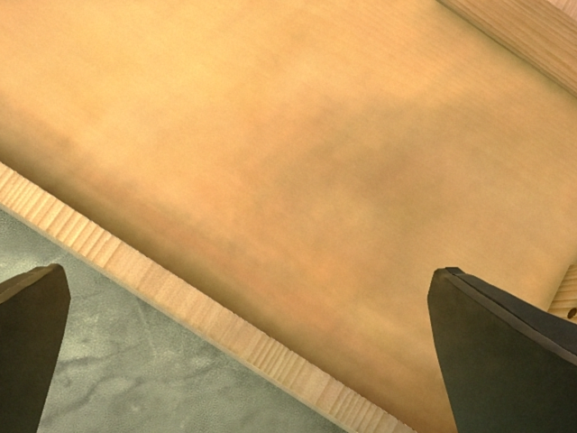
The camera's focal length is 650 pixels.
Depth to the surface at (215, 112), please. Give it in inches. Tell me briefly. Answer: 12.8 in or so.
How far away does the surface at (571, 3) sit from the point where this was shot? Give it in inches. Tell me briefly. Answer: 12.7 in, roughly.
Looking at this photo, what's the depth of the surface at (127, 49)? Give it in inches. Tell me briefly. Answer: That's 12.7 in.
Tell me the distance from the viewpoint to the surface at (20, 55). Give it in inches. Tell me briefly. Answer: The depth is 12.2 in.
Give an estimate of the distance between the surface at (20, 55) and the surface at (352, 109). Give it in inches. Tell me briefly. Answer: 6.6 in
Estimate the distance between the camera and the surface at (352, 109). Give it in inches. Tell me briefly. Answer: Roughly 13.4 in from the viewpoint.
